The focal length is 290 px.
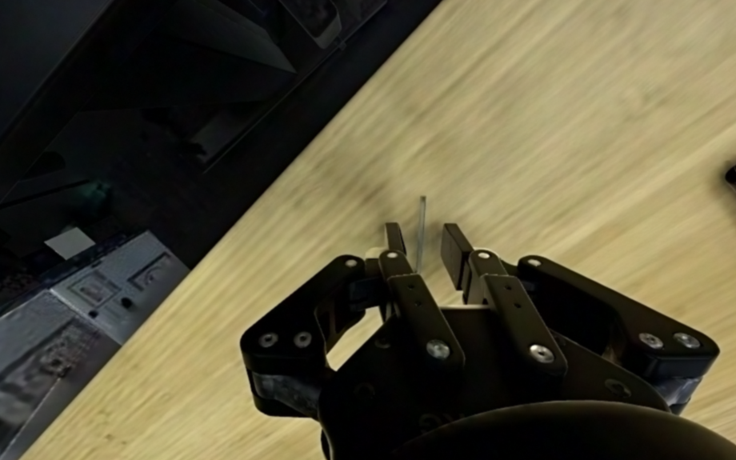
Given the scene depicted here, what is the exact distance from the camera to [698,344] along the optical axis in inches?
3.21

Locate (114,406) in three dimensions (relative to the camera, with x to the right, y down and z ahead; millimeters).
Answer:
(-221, 153, 254)

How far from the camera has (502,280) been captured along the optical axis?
0.103 m

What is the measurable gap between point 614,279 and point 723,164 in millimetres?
83

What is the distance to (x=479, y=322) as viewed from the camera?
9.3 cm

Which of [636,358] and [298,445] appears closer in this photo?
[636,358]

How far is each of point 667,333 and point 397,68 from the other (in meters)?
0.146

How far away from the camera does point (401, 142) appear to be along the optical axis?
6.38 inches

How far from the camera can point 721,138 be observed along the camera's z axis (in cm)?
15.9

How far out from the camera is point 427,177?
0.556ft

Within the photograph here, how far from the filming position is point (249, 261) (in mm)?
194

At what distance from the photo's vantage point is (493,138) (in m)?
0.160

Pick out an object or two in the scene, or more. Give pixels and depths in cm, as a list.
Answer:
- hex key (418, 267): 19.0 cm

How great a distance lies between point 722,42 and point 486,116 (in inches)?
4.37

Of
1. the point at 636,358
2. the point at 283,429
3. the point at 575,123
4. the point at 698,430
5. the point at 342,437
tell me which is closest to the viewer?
the point at 698,430

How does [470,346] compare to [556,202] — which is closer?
[470,346]

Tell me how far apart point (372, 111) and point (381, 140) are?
16 millimetres

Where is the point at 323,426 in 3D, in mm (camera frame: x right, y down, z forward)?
(-10, 44, 67)
